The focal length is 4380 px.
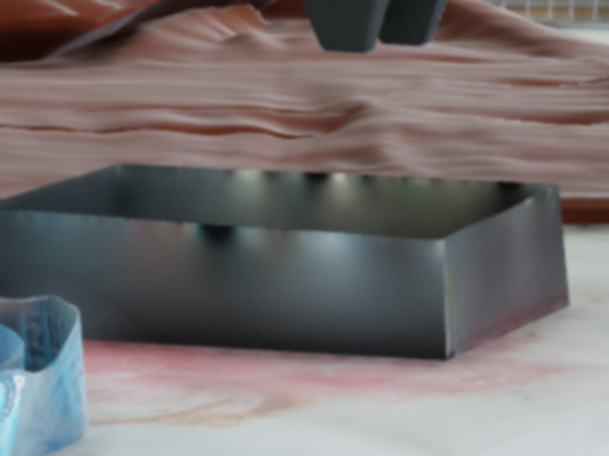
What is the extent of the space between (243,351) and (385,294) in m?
0.040

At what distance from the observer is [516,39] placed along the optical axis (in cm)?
162.7

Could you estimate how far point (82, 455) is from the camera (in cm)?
89.6

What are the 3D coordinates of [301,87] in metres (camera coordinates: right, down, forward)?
(-0.001, -0.048, 1.489)

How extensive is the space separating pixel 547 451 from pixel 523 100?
53.4 cm

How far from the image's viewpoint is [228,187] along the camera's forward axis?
110.0cm

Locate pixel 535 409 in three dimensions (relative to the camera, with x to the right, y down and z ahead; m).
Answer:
(0.049, 0.039, 0.937)

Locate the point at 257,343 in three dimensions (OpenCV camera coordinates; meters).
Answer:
(-0.011, 0.027, 1.014)

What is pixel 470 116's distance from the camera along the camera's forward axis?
140.1 centimetres

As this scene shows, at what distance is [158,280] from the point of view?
1.021m

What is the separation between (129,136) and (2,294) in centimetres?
30.8

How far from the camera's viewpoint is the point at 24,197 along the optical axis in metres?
1.062

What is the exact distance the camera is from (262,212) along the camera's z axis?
109.7 cm

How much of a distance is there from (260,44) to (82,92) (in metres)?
0.133

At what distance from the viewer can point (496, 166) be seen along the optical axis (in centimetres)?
126.8

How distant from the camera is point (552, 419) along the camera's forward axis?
0.926 m
